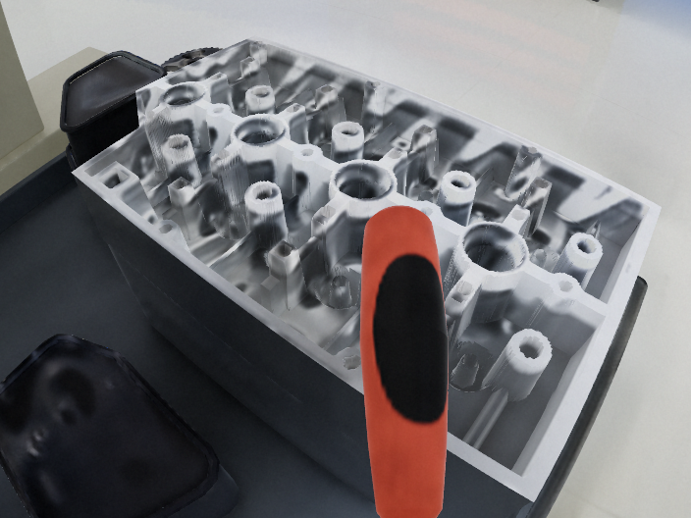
<question>how far away is point [397, 128] from the camera in this shot
Roughly is fine. Reply in plain English.</question>
<answer>In this image, the depth of point [397, 128] is roughly 39cm.</answer>
<question>The black engine cover at [85, 494] vs the ratchet wrench at [407, 253]: is the first one nearer the camera?</question>
<answer>no</answer>
<question>Which one is farther, camera-wise: point [175, 85] or point [201, 247]? Reply in plain English.</question>
<answer>Of point [175, 85] and point [201, 247], the more remote from the camera is point [175, 85].</answer>
<question>Estimate the camera's range to point [158, 317]. Roughly is fine. Reply in plain English.</question>
<answer>The distance from the camera to point [158, 317] is 40cm.</answer>
